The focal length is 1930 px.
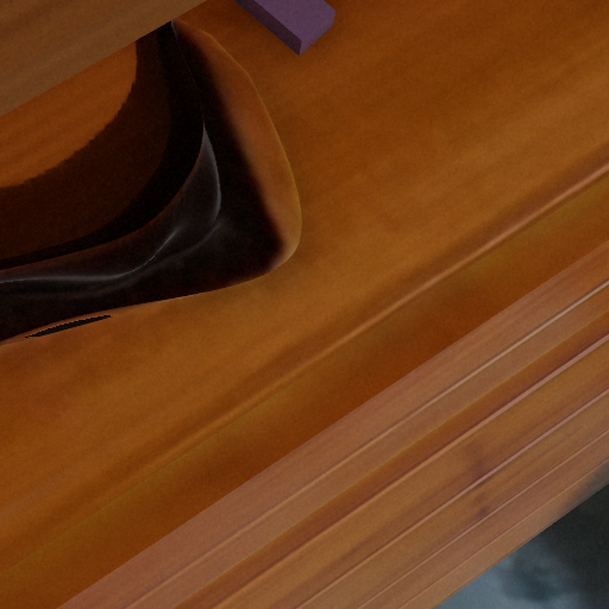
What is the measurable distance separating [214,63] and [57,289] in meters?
0.083

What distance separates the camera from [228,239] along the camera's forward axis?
1.660ft

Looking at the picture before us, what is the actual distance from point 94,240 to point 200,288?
4.8 centimetres

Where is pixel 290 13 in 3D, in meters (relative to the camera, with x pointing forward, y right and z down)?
(0.532, -0.004, -0.080)

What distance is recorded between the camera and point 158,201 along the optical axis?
46.8 cm

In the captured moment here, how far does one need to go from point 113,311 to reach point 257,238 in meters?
0.042

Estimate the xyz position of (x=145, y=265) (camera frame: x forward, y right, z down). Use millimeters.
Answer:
(492, -41, -10)

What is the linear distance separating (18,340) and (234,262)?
0.060m

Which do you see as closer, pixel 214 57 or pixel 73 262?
pixel 73 262

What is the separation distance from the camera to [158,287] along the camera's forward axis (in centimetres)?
49.8

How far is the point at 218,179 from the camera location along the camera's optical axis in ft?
1.657

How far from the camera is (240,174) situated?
514 millimetres

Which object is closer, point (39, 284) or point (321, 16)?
point (39, 284)

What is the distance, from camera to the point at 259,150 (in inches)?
20.38

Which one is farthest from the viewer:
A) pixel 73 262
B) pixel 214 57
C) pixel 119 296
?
pixel 214 57

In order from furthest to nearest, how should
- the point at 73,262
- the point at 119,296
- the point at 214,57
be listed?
the point at 214,57
the point at 119,296
the point at 73,262

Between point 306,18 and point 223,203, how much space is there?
0.061 meters

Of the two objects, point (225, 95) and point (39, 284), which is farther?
point (225, 95)

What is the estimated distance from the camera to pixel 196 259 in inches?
19.76

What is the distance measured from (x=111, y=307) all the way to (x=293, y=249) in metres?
0.051

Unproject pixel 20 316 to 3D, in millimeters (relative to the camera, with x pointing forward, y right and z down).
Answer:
(491, -72, 3)

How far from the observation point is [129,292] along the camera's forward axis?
0.496 meters

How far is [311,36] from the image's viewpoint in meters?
0.533
